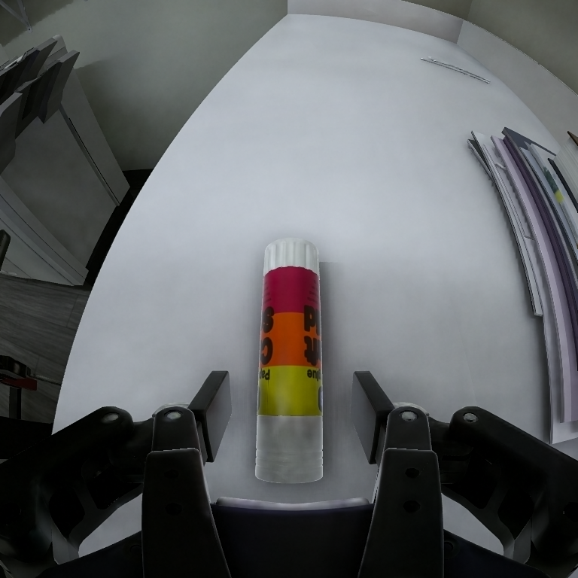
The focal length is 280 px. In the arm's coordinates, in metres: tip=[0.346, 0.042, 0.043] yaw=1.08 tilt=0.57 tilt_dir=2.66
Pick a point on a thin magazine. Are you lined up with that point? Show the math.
Thin magazine: at (533, 165)
Where the gripper would land: (290, 393)
Error right in the image ≈ 0.220 m
Error up in the image ≈ 0.163 m
Image right, in the arm's axes = (cos(yaw), sin(yaw)) = (cos(1.08), sin(1.08)) = (0.471, 0.882)
Image up, in the arm's axes = (-sin(yaw), cos(yaw)) = (-0.882, 0.471)
Move = error right × image right + error up × image up = 0.220 × (0.471, 0.882) + 0.163 × (-0.882, 0.471) = (-0.040, 0.271) m
Goal = tip + move = (0.346, 0.042) + (-0.040, 0.271) = (0.306, 0.313) m
Distance to move = √((-0.040)² + 0.271²) = 0.274 m
Lined up (within 0.02 m)? 0.274 ≥ 0.02, so no
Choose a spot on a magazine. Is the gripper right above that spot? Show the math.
Magazine: at (480, 142)
Where the gripper would land: (290, 393)
Error right in the image ≈ 0.206 m
Error up in the image ≈ 0.230 m
Image right, in the arm's axes = (cos(yaw), sin(yaw)) = (cos(1.08), sin(1.08)) = (0.471, 0.882)
Image up, in the arm's axes = (-sin(yaw), cos(yaw)) = (-0.882, 0.471)
Move = error right × image right + error up × image up = 0.206 × (0.471, 0.882) + 0.230 × (-0.882, 0.471) = (-0.106, 0.290) m
Goal = tip + move = (0.346, 0.042) + (-0.106, 0.290) = (0.240, 0.332) m
Distance to move = √((-0.106)² + 0.290²) = 0.309 m
Lined up (within 0.02 m)? 0.309 ≥ 0.02, so no
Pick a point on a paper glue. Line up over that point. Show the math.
Paper glue: at (285, 259)
Where the gripper would land: (290, 393)
Error right in the image ≈ -0.003 m
Error up in the image ≈ 0.061 m
Image right, in the arm's axes = (cos(yaw), sin(yaw)) = (cos(1.08), sin(1.08)) = (0.471, 0.882)
Image up, in the arm's axes = (-sin(yaw), cos(yaw)) = (-0.882, 0.471)
Move = error right × image right + error up × image up = -0.003 × (0.471, 0.882) + 0.061 × (-0.882, 0.471) = (-0.055, 0.026) m
Goal = tip + move = (0.346, 0.042) + (-0.055, 0.026) = (0.291, 0.068) m
Distance to move = √((-0.055)² + 0.026²) = 0.061 m
Lined up to begin with (within 0.02 m)? 0.061 ≥ 0.02, so no
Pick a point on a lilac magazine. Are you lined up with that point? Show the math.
Lilac magazine: at (533, 221)
Where the gripper would land: (290, 393)
Error right in the image ≈ 0.193 m
Error up in the image ≈ 0.107 m
Image right, in the arm's axes = (cos(yaw), sin(yaw)) = (cos(1.08), sin(1.08)) = (0.471, 0.882)
Image up, in the arm's axes = (-sin(yaw), cos(yaw)) = (-0.882, 0.471)
Move = error right × image right + error up × image up = 0.193 × (0.471, 0.882) + 0.107 × (-0.882, 0.471) = (-0.003, 0.221) m
Goal = tip + move = (0.346, 0.042) + (-0.003, 0.221) = (0.343, 0.263) m
Distance to move = √((-0.003)² + 0.221²) = 0.221 m
Lined up (within 0.02 m)? 0.221 ≥ 0.02, so no
